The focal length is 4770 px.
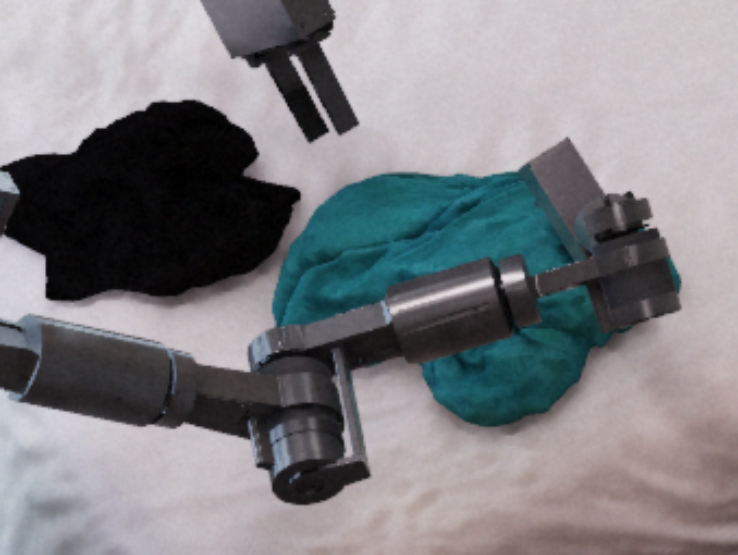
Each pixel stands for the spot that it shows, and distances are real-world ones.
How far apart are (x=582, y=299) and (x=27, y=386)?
711mm

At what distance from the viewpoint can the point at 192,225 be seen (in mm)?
4580

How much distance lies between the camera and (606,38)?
15.711 ft

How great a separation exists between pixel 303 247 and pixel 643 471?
446mm

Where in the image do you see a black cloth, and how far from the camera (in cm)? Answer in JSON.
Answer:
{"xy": [101, 214], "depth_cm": 463.7}

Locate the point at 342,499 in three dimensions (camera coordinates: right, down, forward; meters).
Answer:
(-0.024, 0.202, 4.351)

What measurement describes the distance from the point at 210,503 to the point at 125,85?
64.8 centimetres

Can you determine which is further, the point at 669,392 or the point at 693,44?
the point at 693,44

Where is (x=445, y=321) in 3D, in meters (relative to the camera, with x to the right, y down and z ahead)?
(0.064, 0.037, 4.036)

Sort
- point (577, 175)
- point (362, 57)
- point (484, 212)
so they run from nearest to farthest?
point (577, 175), point (484, 212), point (362, 57)

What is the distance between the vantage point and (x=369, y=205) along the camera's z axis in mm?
4592

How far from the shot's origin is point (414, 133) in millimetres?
4700

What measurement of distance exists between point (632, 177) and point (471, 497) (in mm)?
454

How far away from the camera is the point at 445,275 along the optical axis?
4.05 metres

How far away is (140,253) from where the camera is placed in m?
4.58

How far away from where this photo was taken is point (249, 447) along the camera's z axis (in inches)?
173.34

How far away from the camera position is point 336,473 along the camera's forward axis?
4.00 metres

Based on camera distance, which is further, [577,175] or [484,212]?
[484,212]
